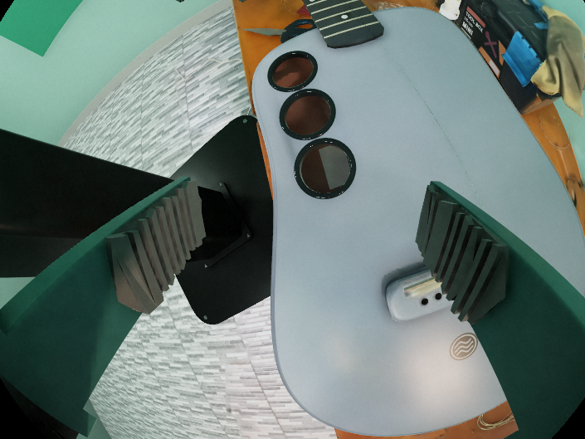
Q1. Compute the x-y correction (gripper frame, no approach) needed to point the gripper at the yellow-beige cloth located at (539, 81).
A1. 0.237 m to the right / 0.096 m up

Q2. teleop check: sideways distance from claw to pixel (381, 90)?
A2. 0.056 m to the right

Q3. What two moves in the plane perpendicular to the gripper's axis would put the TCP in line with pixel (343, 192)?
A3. 0.024 m to the right / 0.026 m down

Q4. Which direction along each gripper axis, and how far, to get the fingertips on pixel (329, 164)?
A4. 0.020 m to the right / 0.030 m down / 0.188 m forward

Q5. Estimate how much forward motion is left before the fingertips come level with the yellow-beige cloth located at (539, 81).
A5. Roughly 0.108 m

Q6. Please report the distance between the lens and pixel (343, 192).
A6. Roughly 0.173 m

